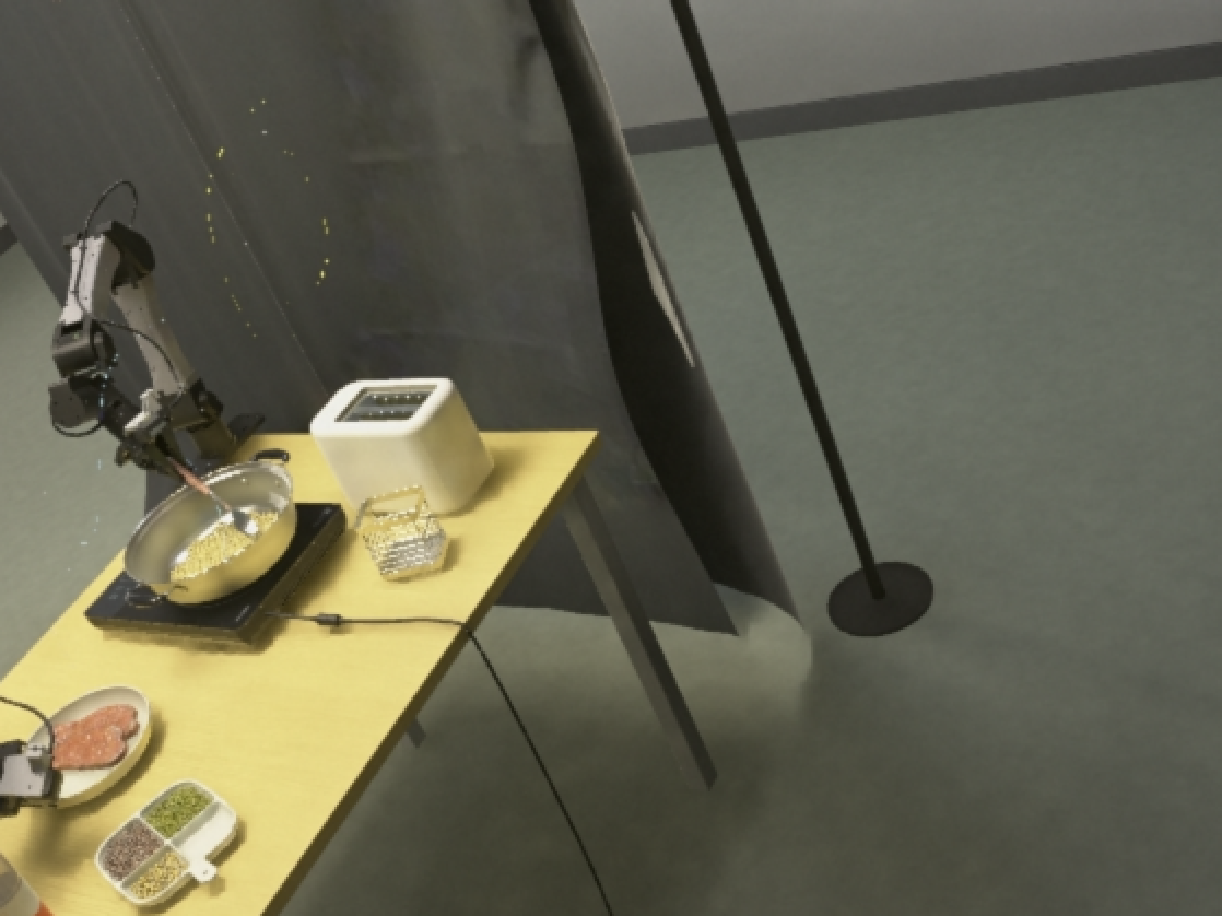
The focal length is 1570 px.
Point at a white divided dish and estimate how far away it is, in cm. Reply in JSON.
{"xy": [160, 853], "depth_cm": 192.6}
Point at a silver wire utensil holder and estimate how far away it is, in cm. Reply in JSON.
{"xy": [392, 560], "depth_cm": 225.9}
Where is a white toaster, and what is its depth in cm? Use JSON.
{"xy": [442, 444], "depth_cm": 225.4}
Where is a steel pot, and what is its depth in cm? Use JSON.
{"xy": [149, 543], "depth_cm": 236.9}
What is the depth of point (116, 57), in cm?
281.5
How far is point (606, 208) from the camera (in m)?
2.59
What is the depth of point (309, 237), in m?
2.89
